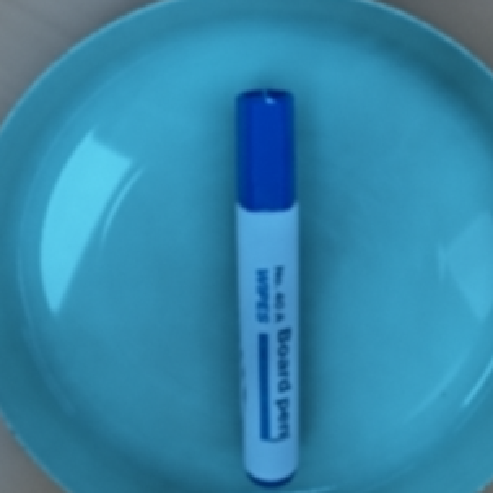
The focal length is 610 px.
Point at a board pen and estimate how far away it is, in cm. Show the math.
Position in the image: (262, 342)
Edges: (239, 344), (299, 344)
Apparent span = 299 − 239 = 60 px
Physical span ≈ 1.8 cm
Depth = focal length × physical span ÷ apparent span = 610 × 1.8 ÷ 60 = 18.3 cm
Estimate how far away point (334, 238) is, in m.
0.191
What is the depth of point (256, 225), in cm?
16.9
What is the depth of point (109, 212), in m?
0.187
